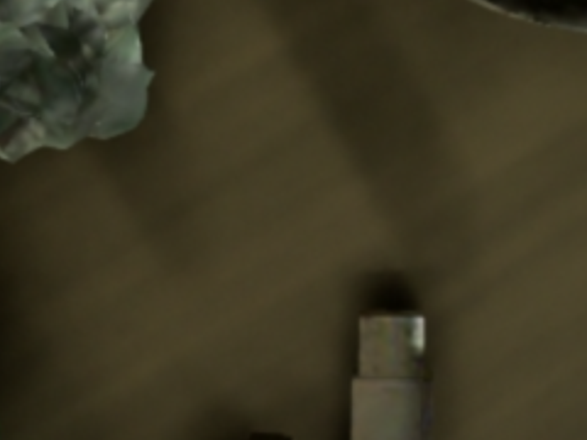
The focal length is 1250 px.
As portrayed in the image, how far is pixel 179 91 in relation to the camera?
0.23 metres

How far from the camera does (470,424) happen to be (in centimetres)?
23.5

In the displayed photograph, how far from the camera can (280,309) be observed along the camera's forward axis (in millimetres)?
234

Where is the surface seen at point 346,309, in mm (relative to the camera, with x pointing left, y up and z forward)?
(-10, -16, 233)

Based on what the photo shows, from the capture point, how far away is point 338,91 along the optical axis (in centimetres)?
22.6

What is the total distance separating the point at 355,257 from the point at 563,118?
0.150ft

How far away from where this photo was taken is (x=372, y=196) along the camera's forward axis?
0.752ft

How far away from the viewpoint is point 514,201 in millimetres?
227

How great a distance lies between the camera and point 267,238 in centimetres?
23.2

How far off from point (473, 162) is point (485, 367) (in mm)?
39

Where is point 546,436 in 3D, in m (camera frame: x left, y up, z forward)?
(-0.048, -0.041, 0.234)

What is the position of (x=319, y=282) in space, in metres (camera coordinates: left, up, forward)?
(-0.005, -0.011, 0.233)

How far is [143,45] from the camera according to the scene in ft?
0.75

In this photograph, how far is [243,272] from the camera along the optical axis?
9.21 inches
